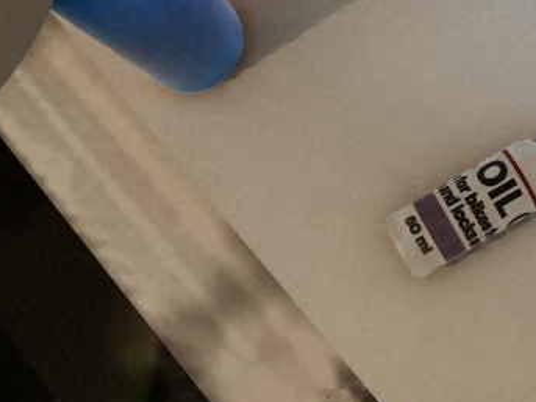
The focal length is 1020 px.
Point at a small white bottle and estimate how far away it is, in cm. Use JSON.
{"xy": [447, 210], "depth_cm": 59.1}
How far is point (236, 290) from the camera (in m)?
0.789
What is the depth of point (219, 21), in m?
0.611
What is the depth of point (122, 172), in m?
0.823
